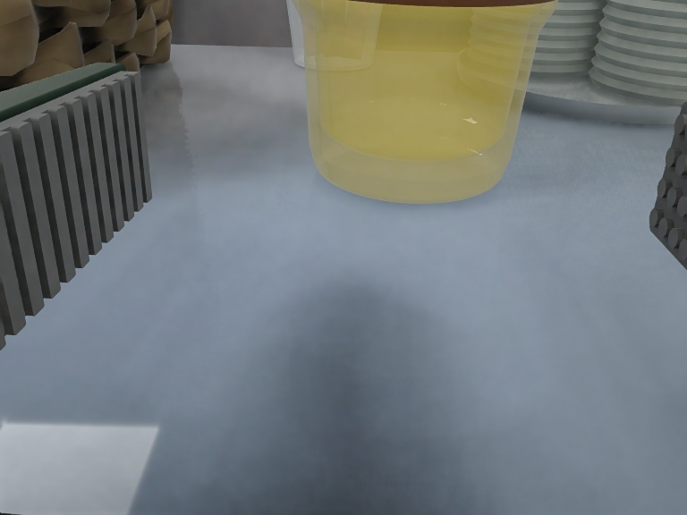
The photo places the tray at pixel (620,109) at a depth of 10.4 inches.
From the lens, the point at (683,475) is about 4.0 inches away.
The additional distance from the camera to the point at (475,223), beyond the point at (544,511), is 3.4 inches.
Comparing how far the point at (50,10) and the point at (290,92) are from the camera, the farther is the point at (290,92).
